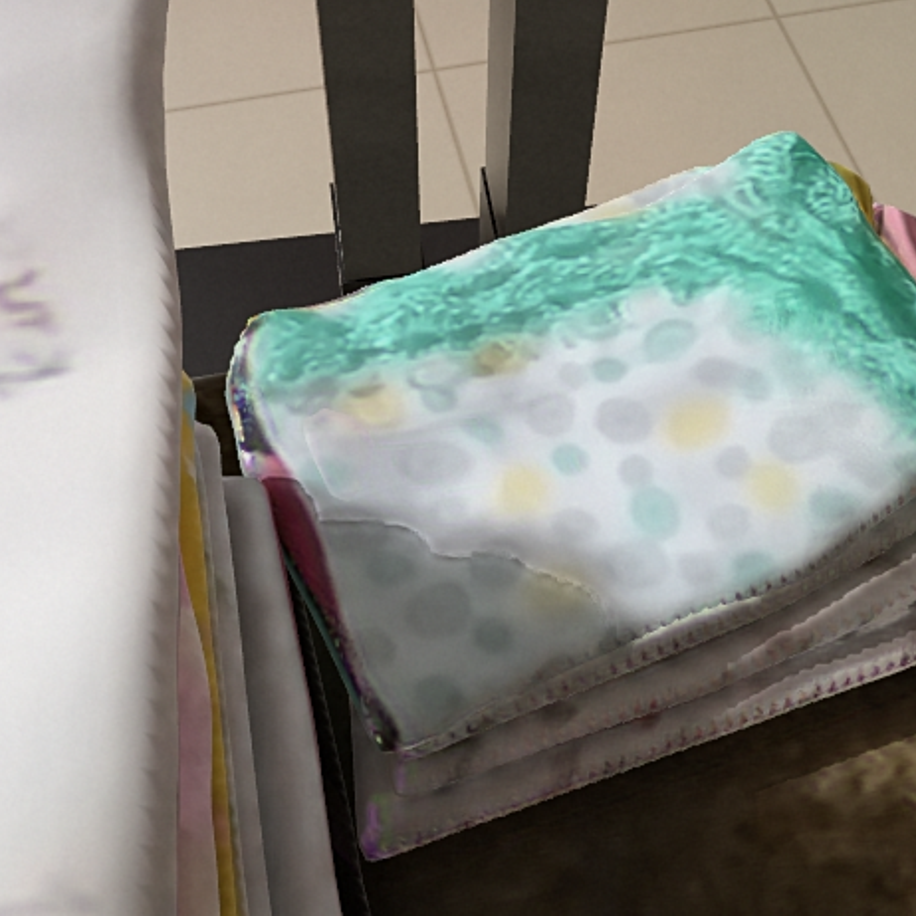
Question: The burp cloth at (748, 415): how long?
a: 74 cm b: 34 cm c: 161 cm d: 16 cm
Answer: d

Question: At what distance from the camera does the dotted cloths at (385, 817) appear?
a: 29 cm b: 276 cm c: 61 cm d: 130 cm
Answer: a

Question: How far off is the burp cloth at (748, 415) from whoever took this picture?
a: 18 cm b: 32 cm
Answer: b

